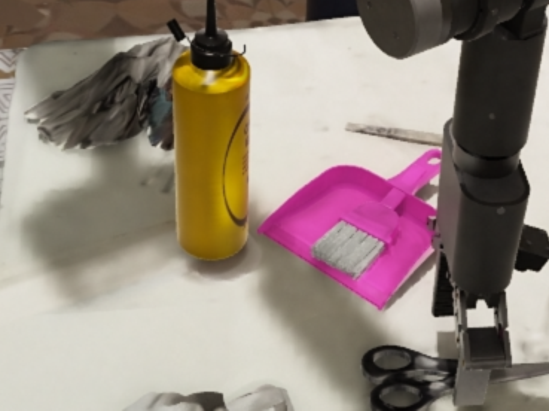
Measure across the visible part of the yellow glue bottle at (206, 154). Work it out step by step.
Physical size ~ 5.9 cm
Edge pixels: (174, 154), (248, 154)
Size in the image = 248 - 174 = 74 px
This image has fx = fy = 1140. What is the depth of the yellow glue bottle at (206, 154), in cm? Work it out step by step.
Depth = focal length * physical size / size in the image = 1140 * 5.9 / 74 = 90.9 cm
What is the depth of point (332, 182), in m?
1.04
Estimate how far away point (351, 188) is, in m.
1.04
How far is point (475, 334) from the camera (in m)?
0.76
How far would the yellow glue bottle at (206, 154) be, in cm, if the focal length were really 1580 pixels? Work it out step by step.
Depth = focal length * physical size / size in the image = 1580 * 5.9 / 74 = 126.0 cm
